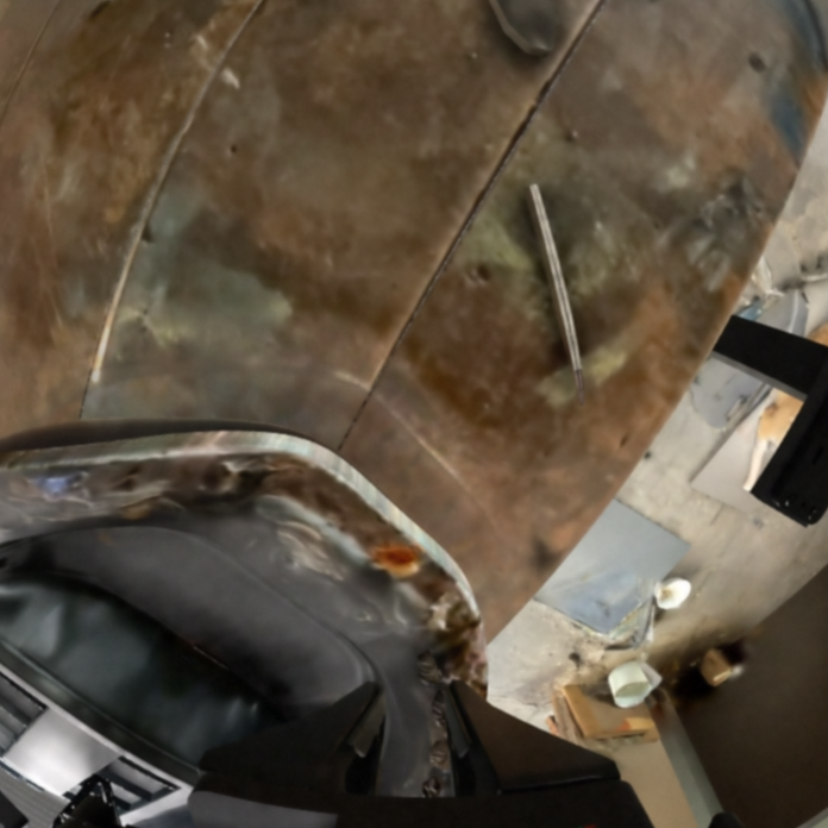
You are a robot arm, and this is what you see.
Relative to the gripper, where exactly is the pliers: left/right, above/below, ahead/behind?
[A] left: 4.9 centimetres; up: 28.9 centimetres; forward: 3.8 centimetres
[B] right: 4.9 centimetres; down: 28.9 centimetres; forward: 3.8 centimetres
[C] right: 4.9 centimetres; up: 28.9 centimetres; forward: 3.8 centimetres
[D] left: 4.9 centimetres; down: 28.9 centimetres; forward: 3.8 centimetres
[C]
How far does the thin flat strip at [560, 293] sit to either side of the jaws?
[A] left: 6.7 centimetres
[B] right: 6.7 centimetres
[B]
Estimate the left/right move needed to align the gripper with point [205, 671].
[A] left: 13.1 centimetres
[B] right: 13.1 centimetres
[A]
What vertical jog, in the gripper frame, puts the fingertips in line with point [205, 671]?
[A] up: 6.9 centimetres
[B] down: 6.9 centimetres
[B]
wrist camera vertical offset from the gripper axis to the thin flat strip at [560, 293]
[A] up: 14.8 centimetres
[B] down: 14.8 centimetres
[A]
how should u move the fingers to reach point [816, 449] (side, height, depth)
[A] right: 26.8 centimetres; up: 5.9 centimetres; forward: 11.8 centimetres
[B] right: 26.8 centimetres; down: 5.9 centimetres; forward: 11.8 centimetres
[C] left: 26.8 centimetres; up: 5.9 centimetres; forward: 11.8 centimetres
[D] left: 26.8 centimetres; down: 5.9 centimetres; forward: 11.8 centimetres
[A]
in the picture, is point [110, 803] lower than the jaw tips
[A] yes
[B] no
[A]
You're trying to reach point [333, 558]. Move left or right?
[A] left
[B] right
[A]
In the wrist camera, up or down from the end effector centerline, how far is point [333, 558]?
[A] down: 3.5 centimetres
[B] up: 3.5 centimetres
[B]
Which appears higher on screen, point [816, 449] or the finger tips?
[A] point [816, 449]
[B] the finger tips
[A]
